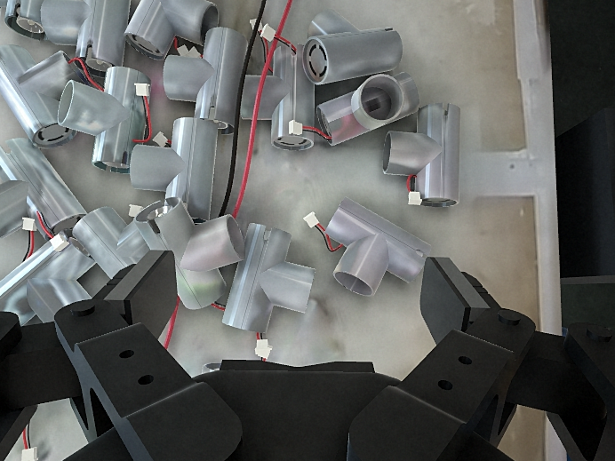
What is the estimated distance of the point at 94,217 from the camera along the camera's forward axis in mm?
298

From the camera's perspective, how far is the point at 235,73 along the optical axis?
0.320 m

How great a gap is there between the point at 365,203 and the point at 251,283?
0.364ft

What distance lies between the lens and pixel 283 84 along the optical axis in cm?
31.4

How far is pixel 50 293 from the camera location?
29.0 centimetres

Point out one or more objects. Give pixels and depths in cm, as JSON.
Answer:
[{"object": "grey housing", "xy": [153, 24], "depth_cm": 32.0}]

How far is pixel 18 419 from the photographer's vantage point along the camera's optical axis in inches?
3.72

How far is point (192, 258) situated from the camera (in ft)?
0.906

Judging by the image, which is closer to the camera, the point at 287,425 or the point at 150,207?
the point at 287,425

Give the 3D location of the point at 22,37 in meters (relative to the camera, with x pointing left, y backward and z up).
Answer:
(0.233, -0.351, 0.158)

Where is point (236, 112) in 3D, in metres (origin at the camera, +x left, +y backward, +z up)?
(0.051, -0.306, 0.085)

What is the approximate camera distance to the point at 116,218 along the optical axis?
307 mm

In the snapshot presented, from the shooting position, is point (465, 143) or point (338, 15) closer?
point (338, 15)

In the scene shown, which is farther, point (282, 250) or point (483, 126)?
point (483, 126)

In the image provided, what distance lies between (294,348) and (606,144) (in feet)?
1.006

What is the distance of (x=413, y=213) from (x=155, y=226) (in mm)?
192

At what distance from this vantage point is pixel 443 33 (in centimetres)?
35.7

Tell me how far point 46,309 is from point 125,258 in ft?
0.199
